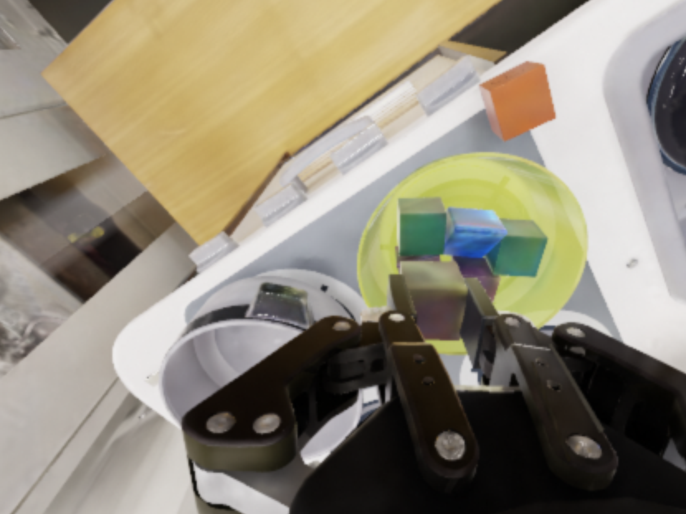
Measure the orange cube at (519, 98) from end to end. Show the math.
Physical size ≈ 3.2 cm
Endpoints: (506, 71), (533, 128)
Size in the image = √((533 − 506)² + (128 − 71)²) = 63 px
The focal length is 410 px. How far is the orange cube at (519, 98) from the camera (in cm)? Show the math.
Depth = focal length × physical size / size in the image = 410 × 3.2 / 63 = 20.8 cm
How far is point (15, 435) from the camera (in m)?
0.516
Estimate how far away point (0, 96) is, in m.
0.728
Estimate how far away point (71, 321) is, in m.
0.647
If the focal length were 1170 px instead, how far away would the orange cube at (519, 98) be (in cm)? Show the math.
Depth = focal length × physical size / size in the image = 1170 × 3.2 / 63 = 59.4 cm
